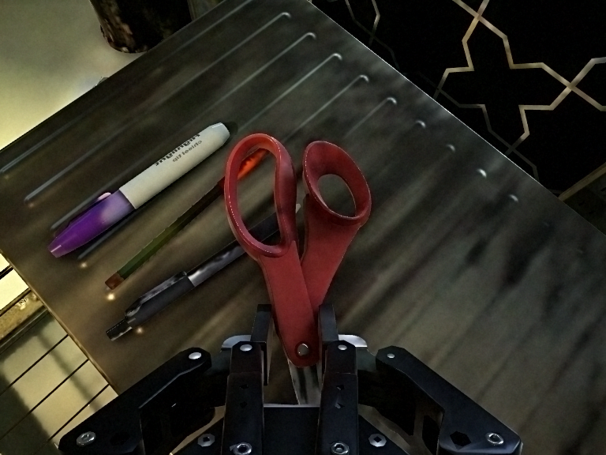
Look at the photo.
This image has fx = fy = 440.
Which sits closer to the camera, the red scissors near [294, 322] or pixel [263, 194], in this frame? red scissors near [294, 322]
What is the distance between the camera and the dark pencil near [207, 201]? [m] Leave out the unit. 0.29
In terms of depth, which comes first from the camera: pixel [371, 437] or the purple white marker near [169, 165]? pixel [371, 437]
Of the black pen near [226, 255] and pixel [454, 28], which has the smaller depth? black pen near [226, 255]
Checking: how far is pixel [438, 203] from my camera right now? [m] Leave out the unit. 0.31
Compute the depth of pixel [295, 155] in camera coordinates. [m] Leave out the unit. 0.32
